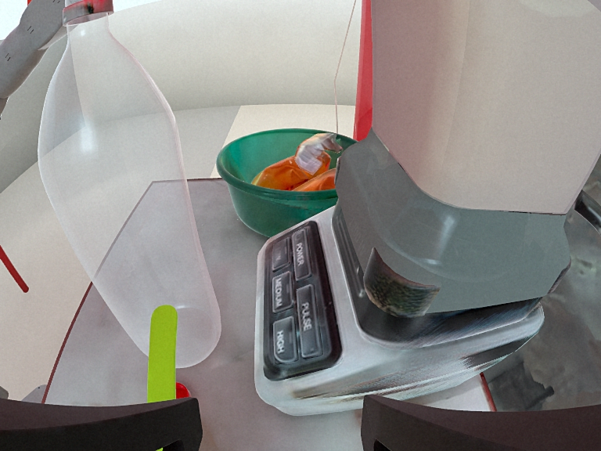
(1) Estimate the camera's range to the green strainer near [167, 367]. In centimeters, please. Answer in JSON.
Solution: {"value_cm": 14.2}
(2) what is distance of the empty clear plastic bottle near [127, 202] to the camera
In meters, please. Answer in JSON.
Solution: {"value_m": 0.138}
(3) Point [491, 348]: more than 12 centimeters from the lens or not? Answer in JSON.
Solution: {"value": true}
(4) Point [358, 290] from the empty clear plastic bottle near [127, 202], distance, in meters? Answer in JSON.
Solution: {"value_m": 0.148}
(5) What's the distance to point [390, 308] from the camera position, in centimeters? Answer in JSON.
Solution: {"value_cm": 12.9}
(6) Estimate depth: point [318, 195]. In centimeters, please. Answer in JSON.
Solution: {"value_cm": 35.3}
